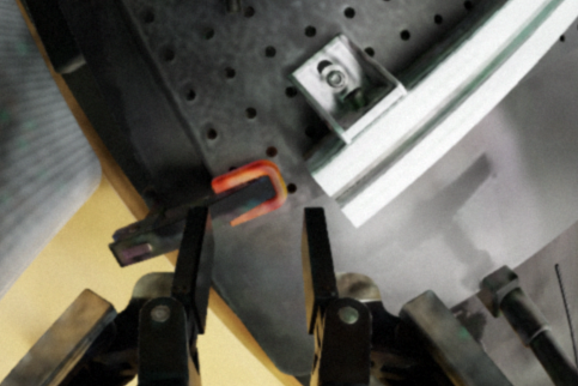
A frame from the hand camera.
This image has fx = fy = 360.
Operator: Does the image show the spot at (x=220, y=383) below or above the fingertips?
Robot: Below.
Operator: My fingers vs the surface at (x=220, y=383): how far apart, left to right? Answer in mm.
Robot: 40 mm to the left.
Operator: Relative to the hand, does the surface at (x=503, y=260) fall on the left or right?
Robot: Right.
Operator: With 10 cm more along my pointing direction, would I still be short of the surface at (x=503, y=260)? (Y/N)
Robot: N.
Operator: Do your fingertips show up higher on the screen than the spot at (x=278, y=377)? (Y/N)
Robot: Y.
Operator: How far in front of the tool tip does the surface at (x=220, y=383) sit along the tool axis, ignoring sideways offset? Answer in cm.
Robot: 3.2 cm.
